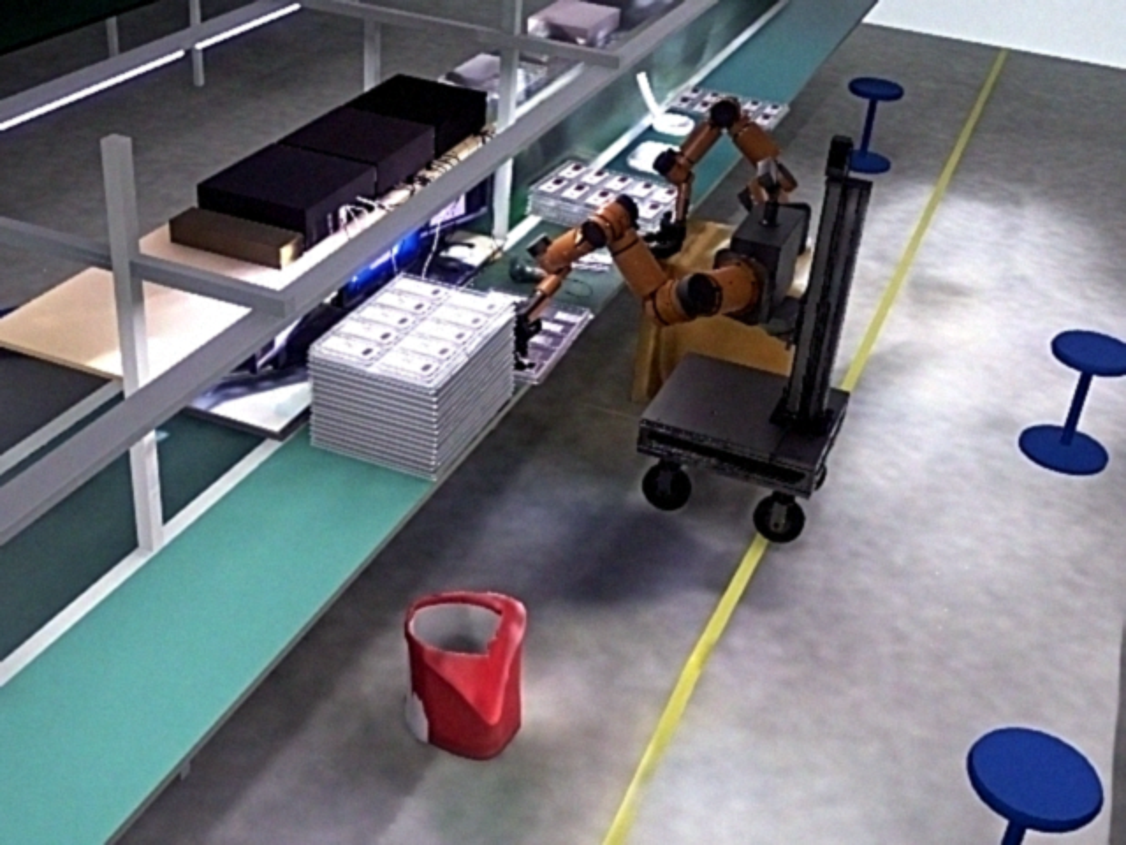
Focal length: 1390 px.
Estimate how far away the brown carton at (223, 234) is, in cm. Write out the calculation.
Real size ≈ 35.9 cm
Edges: (169, 221), (303, 255)
Size in pixels = √((303 - 169)² + (255 - 221)²) = 138 px
Depth = focal length · real size / size in pixels = 1390 · 35.9 / 138 = 361.6 cm
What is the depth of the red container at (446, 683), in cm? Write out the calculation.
Real size ≈ 44.4 cm
Edges: (465, 593), (465, 758)
Size in pixels = 758 - 593 = 165 px
Depth = focal length · real size / size in pixels = 1390 · 44.4 / 165 = 374.0 cm
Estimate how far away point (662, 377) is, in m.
5.402
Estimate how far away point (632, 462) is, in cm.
511.1
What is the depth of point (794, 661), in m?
4.224
